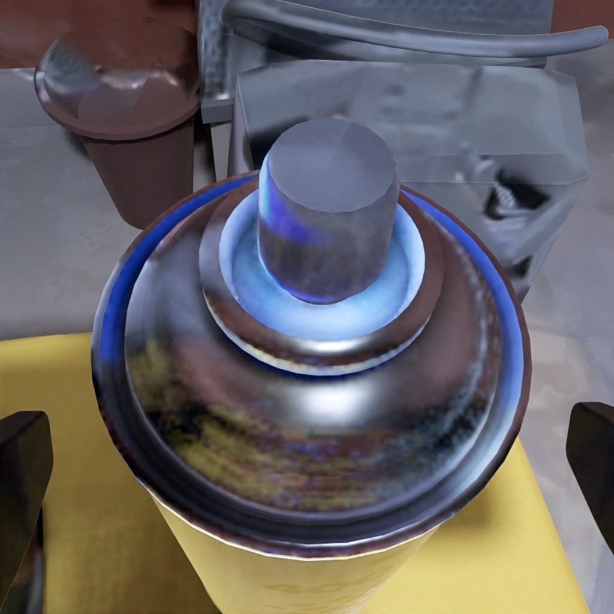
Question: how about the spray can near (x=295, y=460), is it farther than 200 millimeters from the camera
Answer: Nope.

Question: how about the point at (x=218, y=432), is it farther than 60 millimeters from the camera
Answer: Yep.

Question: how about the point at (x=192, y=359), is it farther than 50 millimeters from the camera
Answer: Yep.

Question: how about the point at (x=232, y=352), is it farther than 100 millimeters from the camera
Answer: Nope.

